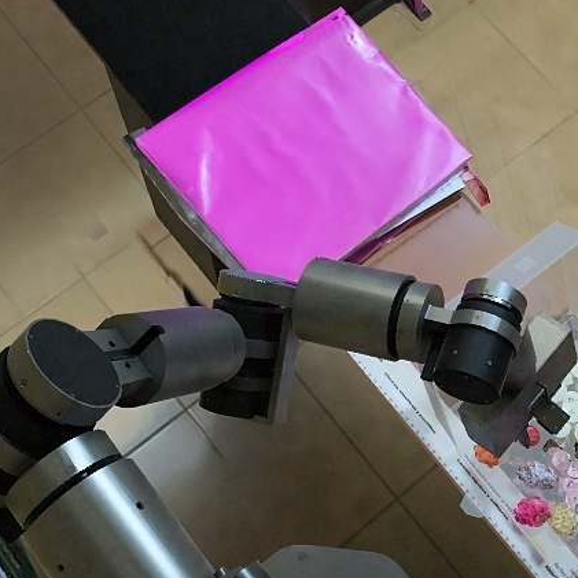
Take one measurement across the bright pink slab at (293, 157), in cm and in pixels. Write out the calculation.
Real span ≈ 32.1 cm
Edges: (204, 223), (403, 77)
Apparent span = √((403 - 204)² + (223 - 77)²) = 247 px
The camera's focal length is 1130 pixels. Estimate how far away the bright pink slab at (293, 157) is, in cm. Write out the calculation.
Distance = focal length · real span / apparent span = 1130 · 32.1 / 247 = 146.9 cm
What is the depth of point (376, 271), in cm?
111.7
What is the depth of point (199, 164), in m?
1.433
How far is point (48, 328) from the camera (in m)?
0.910
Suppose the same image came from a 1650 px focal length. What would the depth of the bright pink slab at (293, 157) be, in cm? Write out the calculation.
Distance = focal length · real span / apparent span = 1650 · 32.1 / 247 = 214.4 cm
